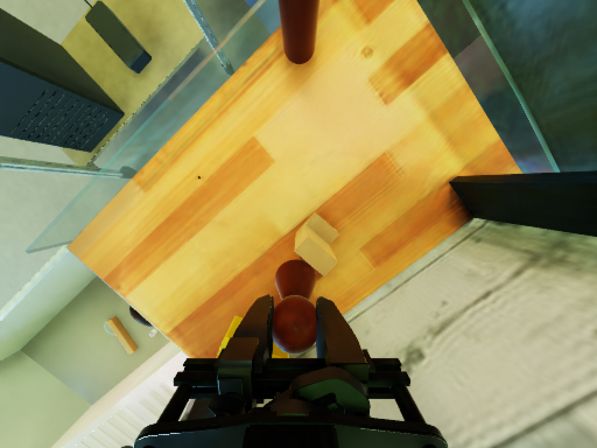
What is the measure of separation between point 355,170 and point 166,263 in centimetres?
21.5

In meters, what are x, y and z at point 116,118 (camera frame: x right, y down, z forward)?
(-0.497, -0.287, 0.486)

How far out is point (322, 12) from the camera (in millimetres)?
148

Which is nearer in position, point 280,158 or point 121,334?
point 280,158

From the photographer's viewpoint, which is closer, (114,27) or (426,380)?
(426,380)

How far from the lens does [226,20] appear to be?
1.982 feet

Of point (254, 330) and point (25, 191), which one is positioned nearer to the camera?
point (254, 330)

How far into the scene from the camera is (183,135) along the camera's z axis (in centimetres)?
16.6

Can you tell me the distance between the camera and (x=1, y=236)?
0.75 metres

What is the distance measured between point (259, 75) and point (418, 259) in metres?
0.23

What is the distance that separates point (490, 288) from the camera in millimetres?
121

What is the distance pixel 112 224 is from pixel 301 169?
0.20 meters

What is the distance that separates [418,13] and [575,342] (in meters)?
0.24

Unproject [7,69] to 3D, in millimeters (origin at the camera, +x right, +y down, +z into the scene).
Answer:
(-490, -260, 301)

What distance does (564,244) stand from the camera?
11.1 cm

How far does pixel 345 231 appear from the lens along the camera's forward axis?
18.1 cm

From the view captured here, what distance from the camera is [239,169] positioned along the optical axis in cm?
17.1
